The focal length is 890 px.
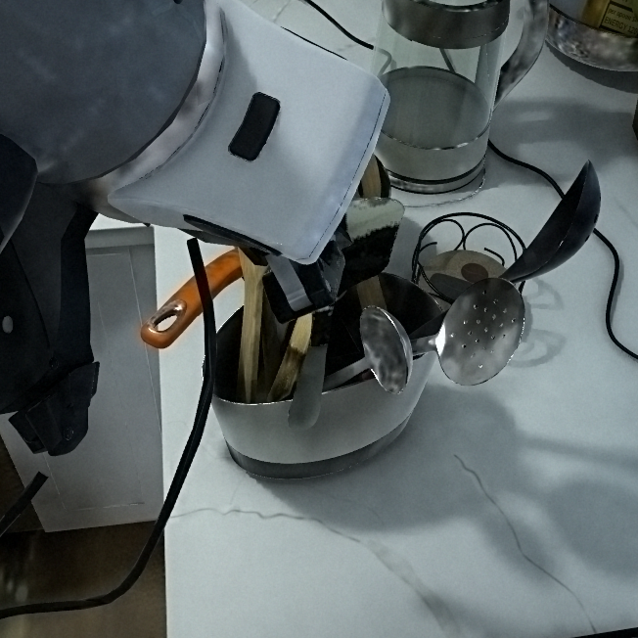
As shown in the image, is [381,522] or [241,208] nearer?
[241,208]

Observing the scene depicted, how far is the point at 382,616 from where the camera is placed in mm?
742

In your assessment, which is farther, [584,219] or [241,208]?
[584,219]

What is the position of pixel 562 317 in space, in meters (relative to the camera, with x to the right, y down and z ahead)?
(0.259, -0.002, 0.940)

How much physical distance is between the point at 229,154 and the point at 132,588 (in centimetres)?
153.9

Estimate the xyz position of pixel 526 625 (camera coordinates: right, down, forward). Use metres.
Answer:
(0.173, 0.255, 0.742)

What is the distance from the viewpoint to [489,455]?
0.837 meters

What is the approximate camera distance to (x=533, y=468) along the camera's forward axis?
83.0 cm

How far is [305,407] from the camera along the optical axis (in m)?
0.616

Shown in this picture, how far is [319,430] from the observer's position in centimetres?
73.1

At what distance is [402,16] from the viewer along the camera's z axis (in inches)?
35.00

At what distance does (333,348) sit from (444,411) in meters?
0.130

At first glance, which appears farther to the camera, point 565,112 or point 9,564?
point 9,564

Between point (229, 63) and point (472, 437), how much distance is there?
2.052 ft

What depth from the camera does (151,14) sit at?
0.818 ft

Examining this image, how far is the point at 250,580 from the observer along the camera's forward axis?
29.80 inches

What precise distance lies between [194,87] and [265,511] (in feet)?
1.903
